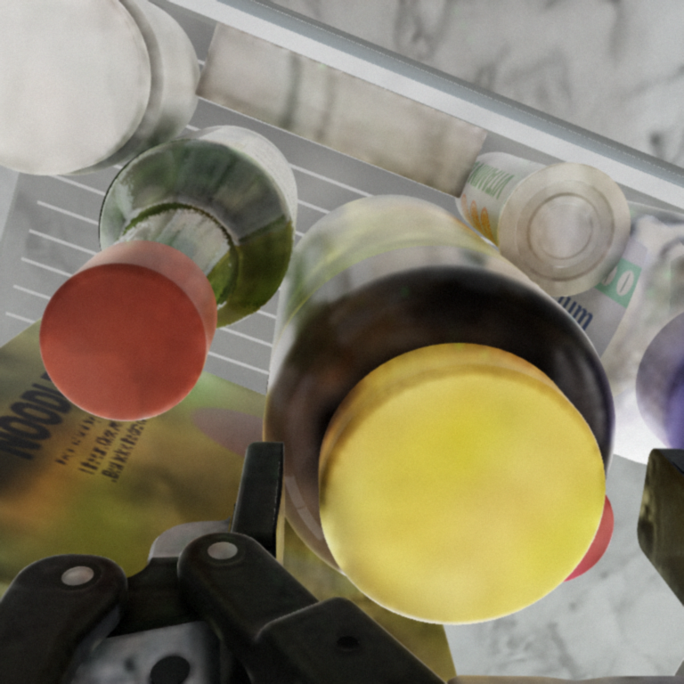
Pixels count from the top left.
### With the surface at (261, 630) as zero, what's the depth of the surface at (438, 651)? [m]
~0.101 meters.

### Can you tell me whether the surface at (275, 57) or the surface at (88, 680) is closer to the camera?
The surface at (88, 680).

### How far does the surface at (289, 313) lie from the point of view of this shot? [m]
~0.207 meters.

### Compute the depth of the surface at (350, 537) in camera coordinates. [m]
~0.156 meters.

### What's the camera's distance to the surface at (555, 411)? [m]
~0.150 meters.

